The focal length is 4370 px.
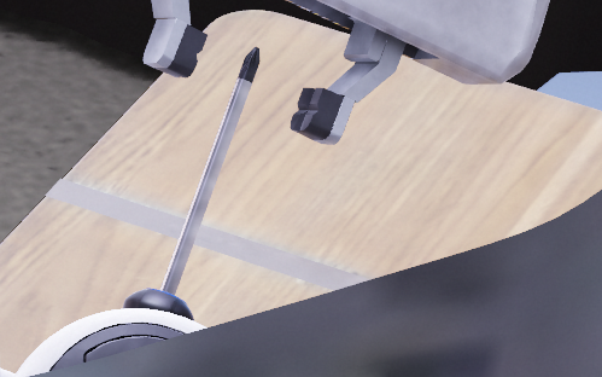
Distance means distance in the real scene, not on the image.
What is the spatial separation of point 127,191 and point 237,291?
10.0cm

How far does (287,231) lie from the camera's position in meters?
2.18

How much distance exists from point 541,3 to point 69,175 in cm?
57.7

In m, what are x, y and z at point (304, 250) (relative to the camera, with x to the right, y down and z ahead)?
(0.002, 0.031, 2.171)

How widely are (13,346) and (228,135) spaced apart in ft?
1.53

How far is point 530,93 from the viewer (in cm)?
231.1

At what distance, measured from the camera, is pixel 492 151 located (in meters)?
2.26

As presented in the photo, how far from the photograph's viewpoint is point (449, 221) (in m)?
2.20

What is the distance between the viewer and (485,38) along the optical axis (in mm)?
1670

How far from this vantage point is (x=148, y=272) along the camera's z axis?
84.41 inches

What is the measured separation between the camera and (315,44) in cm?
233.6

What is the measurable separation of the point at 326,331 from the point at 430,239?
159.5 centimetres

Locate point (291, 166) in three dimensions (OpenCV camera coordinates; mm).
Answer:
(-5, -11, 2234)

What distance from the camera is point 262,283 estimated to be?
2144 mm

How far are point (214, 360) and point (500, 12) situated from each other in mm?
1090

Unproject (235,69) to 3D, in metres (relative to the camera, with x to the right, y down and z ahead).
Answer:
(-0.034, -0.063, 2.308)

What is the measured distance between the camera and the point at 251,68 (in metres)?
1.65
